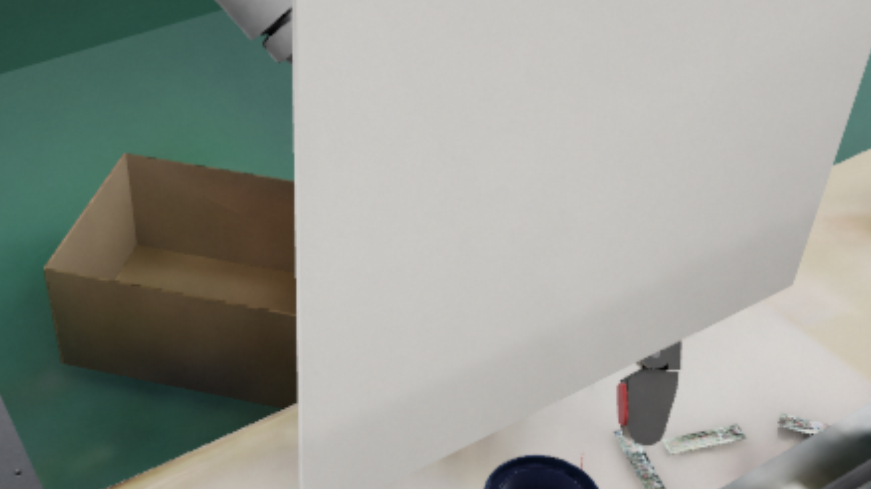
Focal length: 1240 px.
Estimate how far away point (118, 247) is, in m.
2.390
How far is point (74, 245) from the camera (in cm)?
218.5
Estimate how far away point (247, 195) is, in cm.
232.3
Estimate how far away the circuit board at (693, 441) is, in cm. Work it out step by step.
Physical size ≈ 7.2 cm
Edges: (666, 447), (742, 431)
Size in pixels = √((742 − 666)² + (447 − 431)²) = 78 px
Depth = focal length × physical size ÷ size in pixels = 1240 × 7.2 ÷ 78 = 114.5 cm
